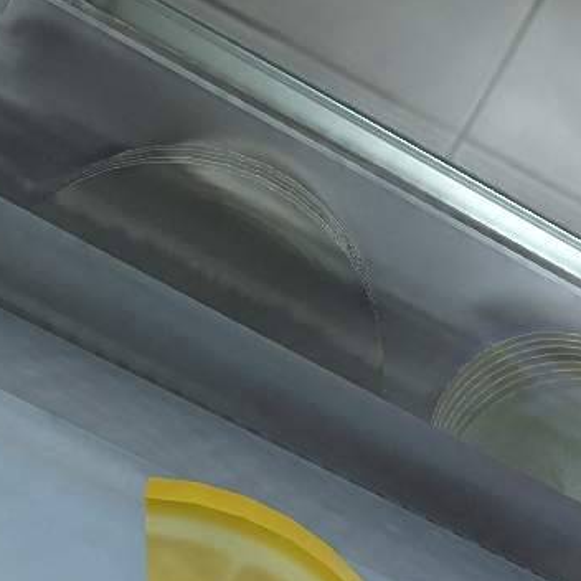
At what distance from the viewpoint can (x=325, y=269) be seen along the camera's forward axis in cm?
59.1

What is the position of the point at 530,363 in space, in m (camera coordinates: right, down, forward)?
(0.114, 0.035, 0.614)

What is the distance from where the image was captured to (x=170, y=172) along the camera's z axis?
1.902 ft

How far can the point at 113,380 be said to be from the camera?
0.484ft

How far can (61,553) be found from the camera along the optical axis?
133 mm

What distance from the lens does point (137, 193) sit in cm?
58.5

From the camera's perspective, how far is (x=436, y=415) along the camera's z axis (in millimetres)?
659

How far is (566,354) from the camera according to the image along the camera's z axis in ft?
2.013

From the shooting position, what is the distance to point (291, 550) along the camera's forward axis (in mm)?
124

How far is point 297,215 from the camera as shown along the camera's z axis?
0.583 metres

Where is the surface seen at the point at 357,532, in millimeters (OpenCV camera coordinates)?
(7, 27, 143)
